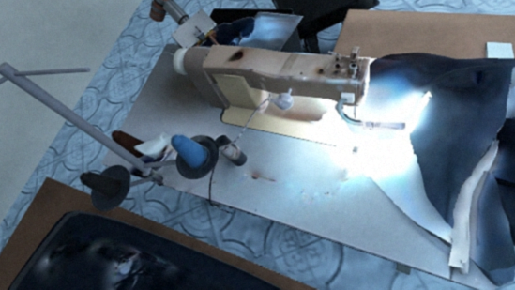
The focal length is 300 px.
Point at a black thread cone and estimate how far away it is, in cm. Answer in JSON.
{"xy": [112, 189], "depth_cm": 88.7}
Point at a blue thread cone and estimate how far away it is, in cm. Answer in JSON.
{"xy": [189, 150], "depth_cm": 70.2}
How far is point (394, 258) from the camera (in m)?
0.64
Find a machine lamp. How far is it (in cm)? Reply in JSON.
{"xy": [393, 127], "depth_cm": 63.6}
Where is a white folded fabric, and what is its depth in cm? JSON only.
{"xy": [150, 149], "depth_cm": 92.1}
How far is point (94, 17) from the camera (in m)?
2.40
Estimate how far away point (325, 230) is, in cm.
71.1
